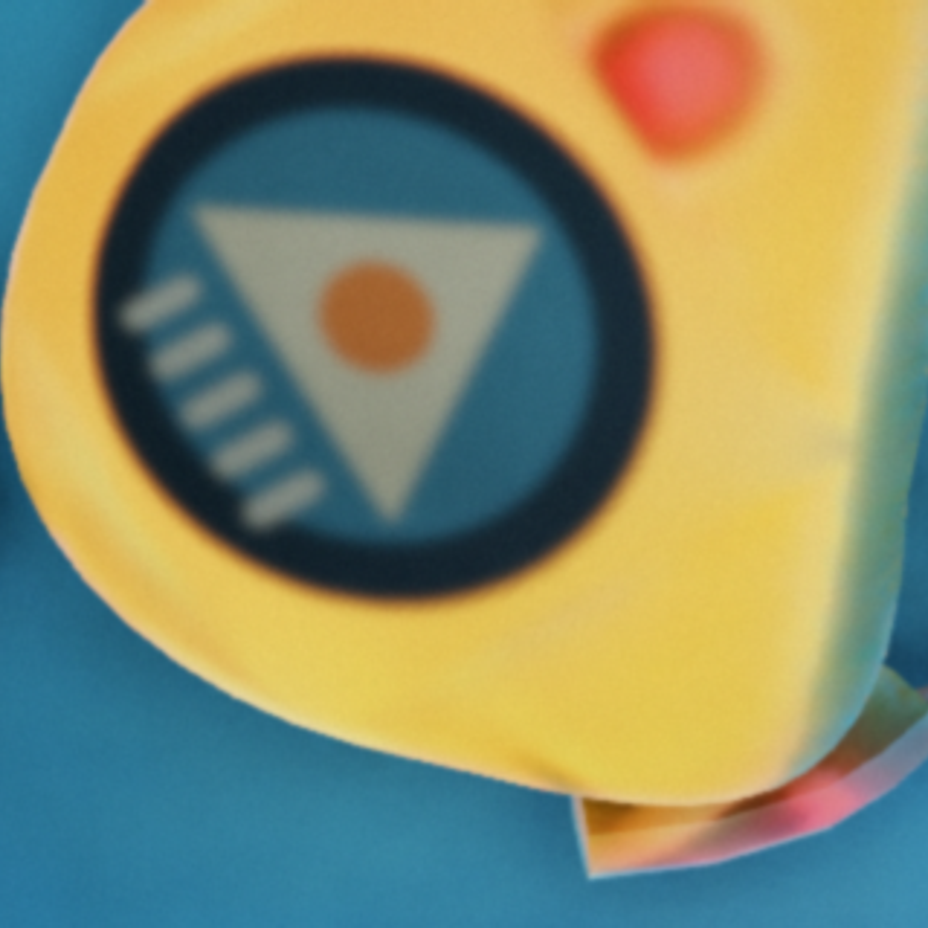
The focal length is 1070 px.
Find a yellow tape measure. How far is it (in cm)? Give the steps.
Location: (627, 448)
Edges: (11, 439), (919, 439)
Apparent size = 919 - 11 = 908 px
Real size ≈ 5.7 cm
Depth = focal length × real size / apparent size = 1070 × 5.7 / 908 = 6.7 cm
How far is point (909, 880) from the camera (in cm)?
9.8
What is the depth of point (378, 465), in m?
0.064
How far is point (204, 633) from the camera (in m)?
0.065
